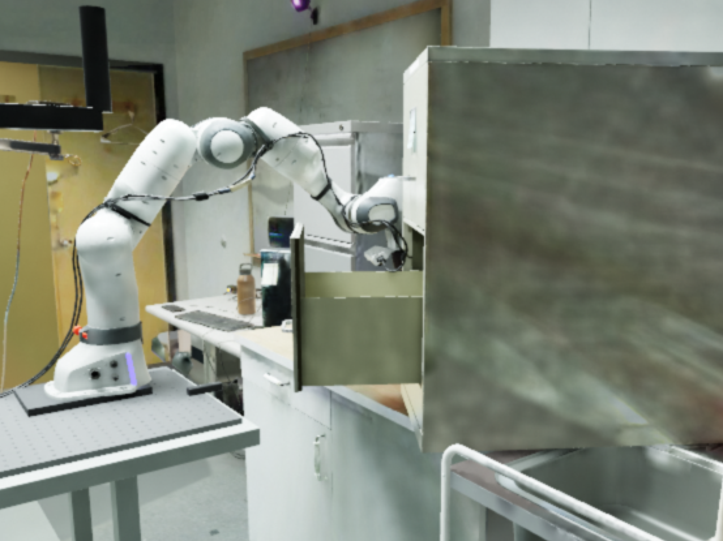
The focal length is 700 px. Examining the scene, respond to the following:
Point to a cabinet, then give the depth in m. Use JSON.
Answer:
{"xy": [653, 232], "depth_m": 1.332}

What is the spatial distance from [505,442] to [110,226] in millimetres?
920

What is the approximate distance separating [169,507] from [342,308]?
2.062 metres

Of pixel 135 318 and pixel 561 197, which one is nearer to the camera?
pixel 561 197

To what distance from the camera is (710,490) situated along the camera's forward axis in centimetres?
131.0

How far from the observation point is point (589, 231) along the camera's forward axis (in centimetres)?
132.5

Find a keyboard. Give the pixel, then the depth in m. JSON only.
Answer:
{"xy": [213, 322], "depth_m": 3.244}

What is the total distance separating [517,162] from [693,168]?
0.342 metres

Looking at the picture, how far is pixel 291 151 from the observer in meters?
1.606

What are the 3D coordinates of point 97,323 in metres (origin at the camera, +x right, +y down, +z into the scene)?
(-0.578, 0.118, 1.557)

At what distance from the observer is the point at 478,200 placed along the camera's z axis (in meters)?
1.305

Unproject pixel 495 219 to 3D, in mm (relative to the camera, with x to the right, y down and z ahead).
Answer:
(251, -95, 1312)

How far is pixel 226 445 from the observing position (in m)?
1.381

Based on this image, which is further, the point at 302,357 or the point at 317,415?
the point at 317,415

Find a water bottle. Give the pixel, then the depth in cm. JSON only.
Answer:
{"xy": [246, 290], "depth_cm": 342.4}

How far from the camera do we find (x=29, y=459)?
1.242 meters

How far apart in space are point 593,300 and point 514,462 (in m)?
0.350

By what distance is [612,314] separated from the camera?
1.352 meters

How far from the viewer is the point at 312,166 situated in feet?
5.384
